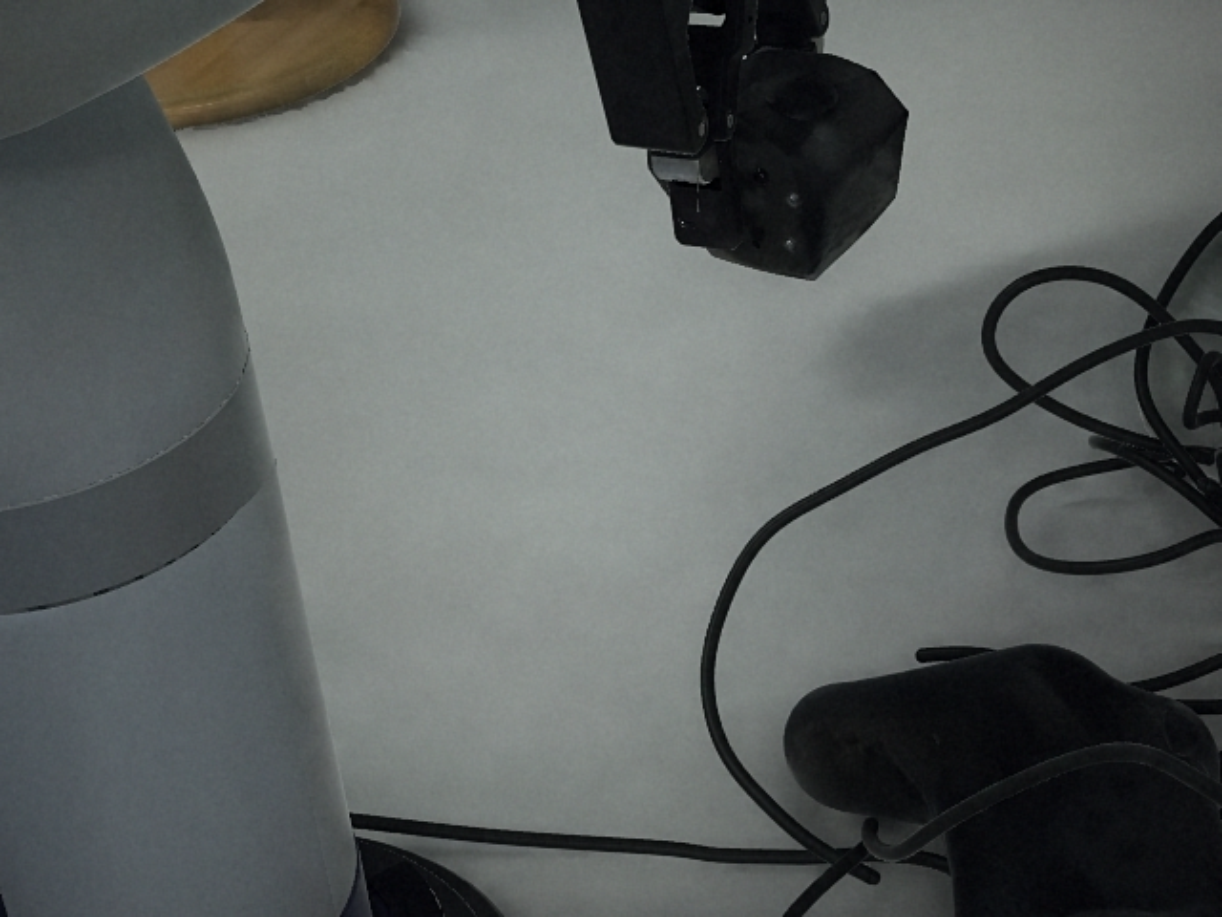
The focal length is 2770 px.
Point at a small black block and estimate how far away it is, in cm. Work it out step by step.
Pixel: (812, 170)
Endpoints: (791, 276), (832, 53)
Span in the image = √((832 − 791)² + (276 − 53)²) = 227 px
Real span ≈ 7.1 cm
Distance = focal length × real span ÷ span in the image = 2770 × 7.1 ÷ 227 = 86.6 cm
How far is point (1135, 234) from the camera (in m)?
0.940
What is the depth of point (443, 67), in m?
1.111
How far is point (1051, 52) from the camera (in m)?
1.065
